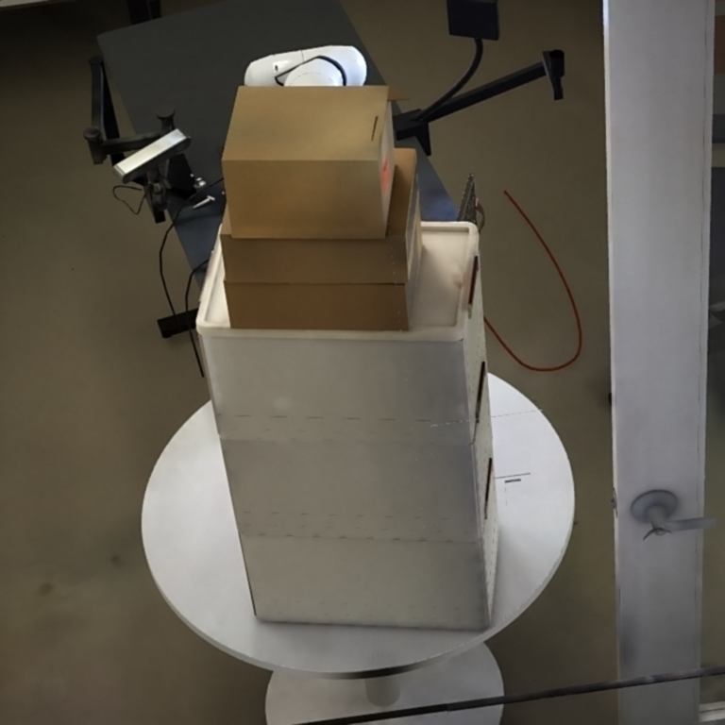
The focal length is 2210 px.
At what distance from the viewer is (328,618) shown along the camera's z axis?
4435mm

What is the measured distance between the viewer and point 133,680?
5.31 metres

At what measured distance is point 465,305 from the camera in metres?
3.87

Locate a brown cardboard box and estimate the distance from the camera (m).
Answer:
(378, 308), 3.805 m

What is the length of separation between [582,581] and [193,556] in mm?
1191

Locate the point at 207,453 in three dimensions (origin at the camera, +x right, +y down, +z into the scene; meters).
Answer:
(-0.338, 0.198, 4.813)

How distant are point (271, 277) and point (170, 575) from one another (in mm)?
1016

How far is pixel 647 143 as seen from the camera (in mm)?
3613

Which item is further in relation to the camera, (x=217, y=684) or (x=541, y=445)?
(x=217, y=684)

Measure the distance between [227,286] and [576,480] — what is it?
2.02m

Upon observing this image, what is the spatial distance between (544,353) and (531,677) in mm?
1080

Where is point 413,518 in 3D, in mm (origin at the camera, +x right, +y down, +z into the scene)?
(97, 295, 4183)

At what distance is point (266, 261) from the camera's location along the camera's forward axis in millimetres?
3760

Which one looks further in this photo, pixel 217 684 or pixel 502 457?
pixel 217 684

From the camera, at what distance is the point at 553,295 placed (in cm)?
611.7

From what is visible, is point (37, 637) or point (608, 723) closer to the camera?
point (608, 723)

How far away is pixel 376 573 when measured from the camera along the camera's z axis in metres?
4.32

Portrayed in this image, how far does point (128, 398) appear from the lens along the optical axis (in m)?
5.99
